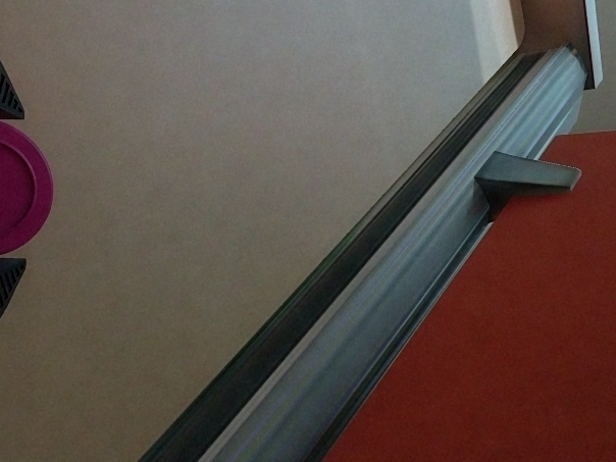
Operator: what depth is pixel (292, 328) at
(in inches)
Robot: 15.5
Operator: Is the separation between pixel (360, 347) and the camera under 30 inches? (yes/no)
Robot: Yes
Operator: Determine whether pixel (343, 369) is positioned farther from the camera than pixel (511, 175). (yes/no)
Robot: No
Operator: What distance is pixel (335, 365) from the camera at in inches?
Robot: 14.5
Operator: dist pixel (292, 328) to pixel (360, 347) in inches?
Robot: 2.2
